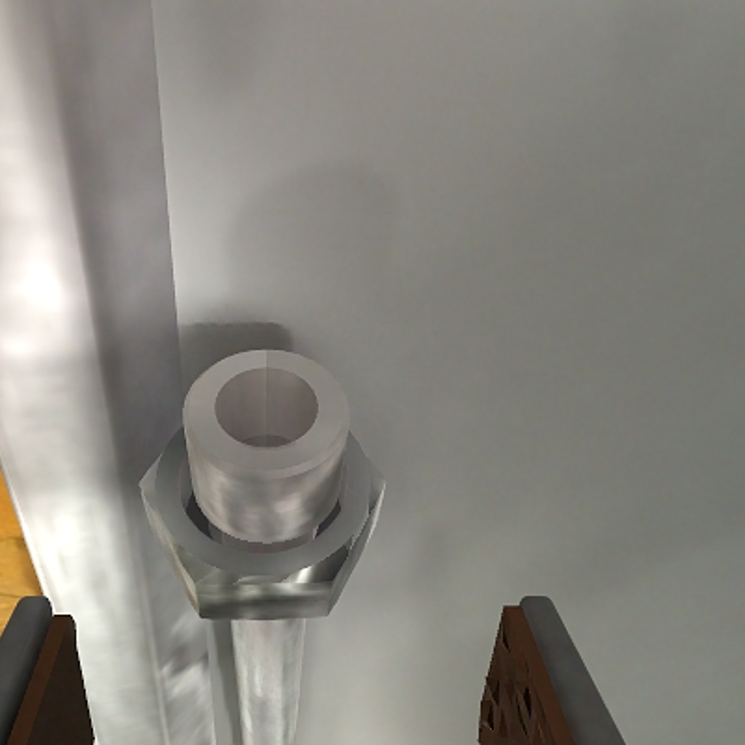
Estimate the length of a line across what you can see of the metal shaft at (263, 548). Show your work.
True span ≈ 4.2 cm
Opposite edges: (180, 584), (381, 499)
Span in the image = √((381 − 180)² + (584 − 499)²) = 218 px
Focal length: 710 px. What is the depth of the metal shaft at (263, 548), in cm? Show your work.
Depth = focal length × true span ÷ span in the image = 710 × 4.2 ÷ 218 = 13.7 cm
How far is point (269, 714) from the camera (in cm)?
21.6
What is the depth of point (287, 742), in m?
0.25
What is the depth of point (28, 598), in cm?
8.8
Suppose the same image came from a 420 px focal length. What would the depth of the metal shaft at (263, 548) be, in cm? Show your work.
Depth = focal length × true span ÷ span in the image = 420 × 4.2 ÷ 218 = 8.1 cm
